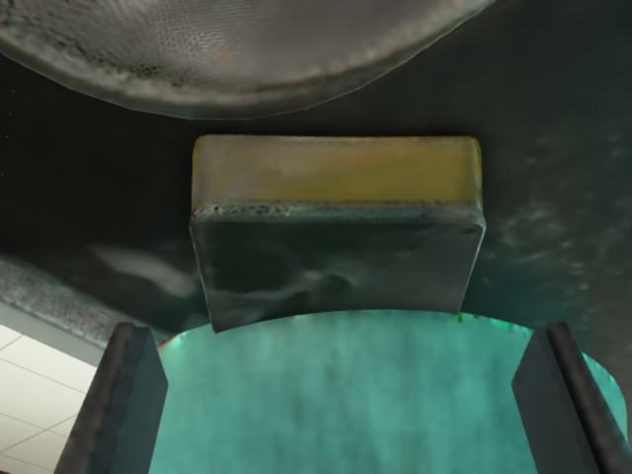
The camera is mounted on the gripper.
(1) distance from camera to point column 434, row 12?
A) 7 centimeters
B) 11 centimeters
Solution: B) 11 centimeters
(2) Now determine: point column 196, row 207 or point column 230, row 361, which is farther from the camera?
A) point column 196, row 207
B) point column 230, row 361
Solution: B) point column 230, row 361
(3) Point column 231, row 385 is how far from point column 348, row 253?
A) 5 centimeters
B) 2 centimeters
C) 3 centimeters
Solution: A) 5 centimeters
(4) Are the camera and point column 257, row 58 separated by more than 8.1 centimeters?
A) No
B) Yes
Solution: B) Yes
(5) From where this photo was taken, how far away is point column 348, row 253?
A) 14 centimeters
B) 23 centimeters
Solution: A) 14 centimeters
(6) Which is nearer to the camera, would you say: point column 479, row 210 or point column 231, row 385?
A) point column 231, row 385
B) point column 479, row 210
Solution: B) point column 479, row 210
